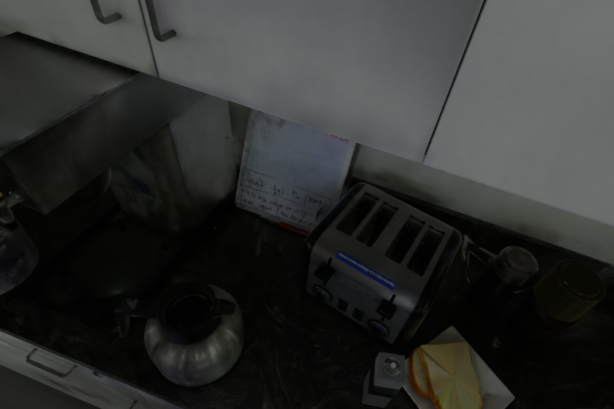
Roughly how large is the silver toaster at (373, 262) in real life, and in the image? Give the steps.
Actual span ≈ 27.0 cm
Endpoints: (311, 231), (436, 294)
Apparent span = √((436 - 311)² + (294 - 231)²) = 140 px
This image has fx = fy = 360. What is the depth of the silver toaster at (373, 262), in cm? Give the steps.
Distance = focal length × actual span / apparent span = 360 × 27.0 / 140 = 69.4 cm
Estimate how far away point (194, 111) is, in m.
0.69
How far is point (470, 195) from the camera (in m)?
0.90
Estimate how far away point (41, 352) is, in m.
0.80
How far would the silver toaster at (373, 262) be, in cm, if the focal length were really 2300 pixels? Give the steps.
Distance = focal length × actual span / apparent span = 2300 × 27.0 / 140 = 443.6 cm
